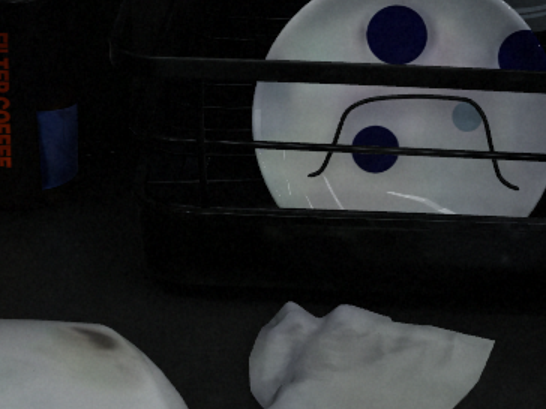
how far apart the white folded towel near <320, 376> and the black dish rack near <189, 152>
Roughly 0.23 metres

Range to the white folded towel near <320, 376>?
Roughly 1.43 metres

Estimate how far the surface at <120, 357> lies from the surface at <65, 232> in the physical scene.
Roughly 0.76 metres

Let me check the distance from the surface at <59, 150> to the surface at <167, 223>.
Roughly 0.12 metres

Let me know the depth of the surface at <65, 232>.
Roughly 1.58 metres

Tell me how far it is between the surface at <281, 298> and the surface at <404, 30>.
Roughly 0.13 metres

